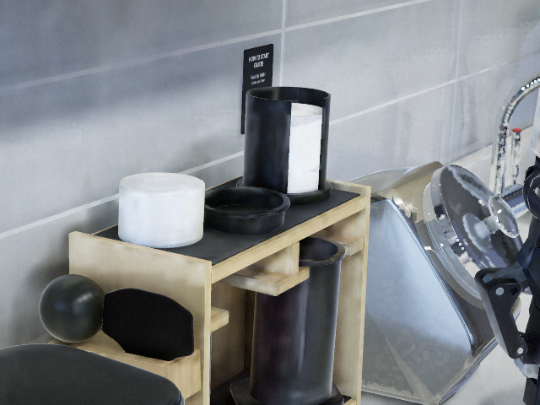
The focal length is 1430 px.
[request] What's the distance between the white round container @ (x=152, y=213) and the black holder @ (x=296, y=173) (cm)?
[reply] My estimate is 16.5 centimetres.
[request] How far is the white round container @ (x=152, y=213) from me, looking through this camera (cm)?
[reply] The white round container @ (x=152, y=213) sits about 100.4 centimetres away.
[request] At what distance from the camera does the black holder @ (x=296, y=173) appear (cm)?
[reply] Roughly 112.8 centimetres from the viewpoint.
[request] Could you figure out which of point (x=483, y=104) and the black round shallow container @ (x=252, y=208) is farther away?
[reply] Point (x=483, y=104) lies farther out.
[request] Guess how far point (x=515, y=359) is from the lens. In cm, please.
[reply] Around 96.7 centimetres.
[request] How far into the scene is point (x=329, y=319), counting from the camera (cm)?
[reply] That's 112.8 centimetres.
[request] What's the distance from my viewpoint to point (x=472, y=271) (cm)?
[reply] 118.2 centimetres or so.
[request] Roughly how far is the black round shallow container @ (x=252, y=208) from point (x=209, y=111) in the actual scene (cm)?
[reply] 13.5 centimetres
